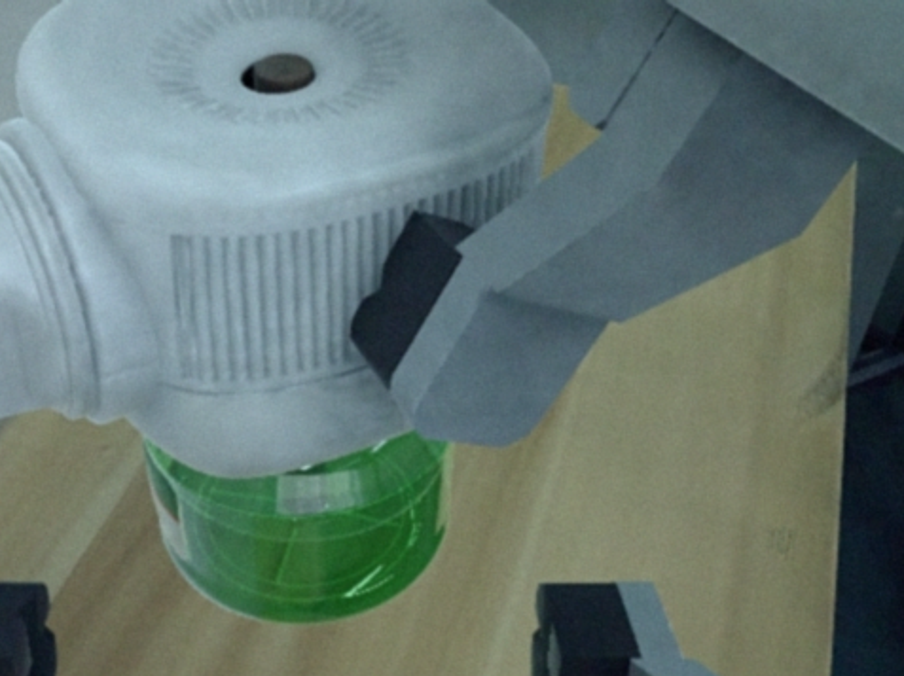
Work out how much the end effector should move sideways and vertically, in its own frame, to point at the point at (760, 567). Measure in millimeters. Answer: 149 millimeters to the right / 140 millimeters down.
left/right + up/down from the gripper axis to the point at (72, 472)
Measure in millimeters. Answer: 92 millimeters to the left / 128 millimeters down.
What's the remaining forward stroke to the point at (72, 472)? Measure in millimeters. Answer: 241 millimeters.
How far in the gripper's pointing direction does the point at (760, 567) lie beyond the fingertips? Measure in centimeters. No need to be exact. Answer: 20 centimeters.
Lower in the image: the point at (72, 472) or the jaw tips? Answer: The jaw tips.
